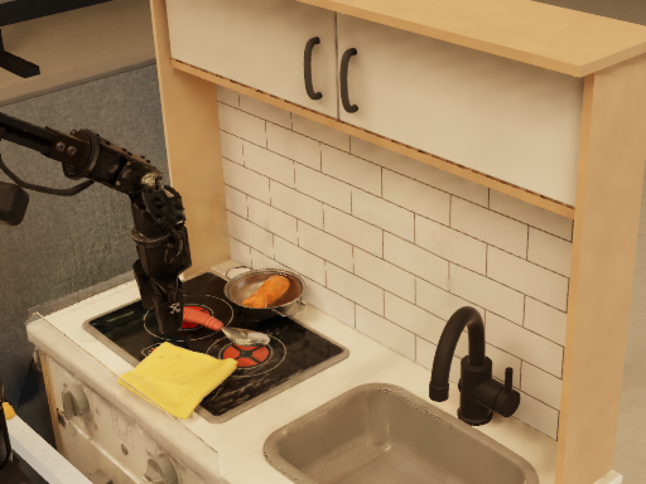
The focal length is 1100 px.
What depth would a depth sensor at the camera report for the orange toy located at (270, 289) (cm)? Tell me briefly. It's about 132.8 cm away.
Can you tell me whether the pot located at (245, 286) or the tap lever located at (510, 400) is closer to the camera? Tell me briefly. The closer one is the tap lever.
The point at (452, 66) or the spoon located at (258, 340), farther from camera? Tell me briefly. The more distant is the spoon located at (258, 340).
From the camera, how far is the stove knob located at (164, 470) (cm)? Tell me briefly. Roughly 115.1 cm from the viewpoint.
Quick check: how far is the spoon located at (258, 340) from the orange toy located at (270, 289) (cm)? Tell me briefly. approx 8.6 cm
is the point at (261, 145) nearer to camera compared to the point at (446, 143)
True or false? false
